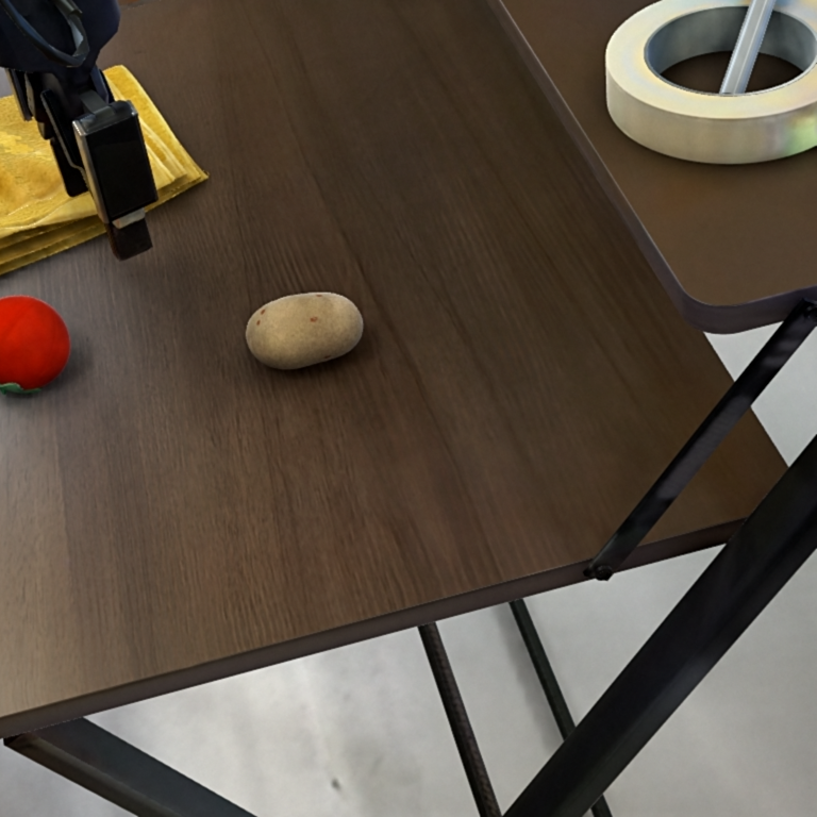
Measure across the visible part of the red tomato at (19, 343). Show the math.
True size: about 5.4 cm
Edges: (17, 295), (22, 393)
Size in pixels = sqrt((22 - 17)^2 + (393 - 295)^2) = 98 px
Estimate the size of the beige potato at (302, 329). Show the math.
True size: about 6.3 cm
Edges: (247, 344), (360, 314)
Size in pixels = sqrt((360 - 247)^2 + (344 - 314)^2) = 117 px
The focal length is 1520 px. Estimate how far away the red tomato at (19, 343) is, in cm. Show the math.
Depth = focal length * true size / size in pixels = 1520 * 5.4 / 98 = 83.8 cm
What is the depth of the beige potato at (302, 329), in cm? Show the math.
Depth = focal length * true size / size in pixels = 1520 * 6.3 / 117 = 81.8 cm
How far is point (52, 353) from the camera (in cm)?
83.9
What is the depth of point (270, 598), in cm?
71.5
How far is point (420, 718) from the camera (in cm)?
149.3
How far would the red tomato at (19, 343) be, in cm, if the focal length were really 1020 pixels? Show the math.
Depth = focal length * true size / size in pixels = 1020 * 5.4 / 98 = 56.2 cm
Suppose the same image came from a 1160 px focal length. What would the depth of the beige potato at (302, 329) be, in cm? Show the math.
Depth = focal length * true size / size in pixels = 1160 * 6.3 / 117 = 62.5 cm
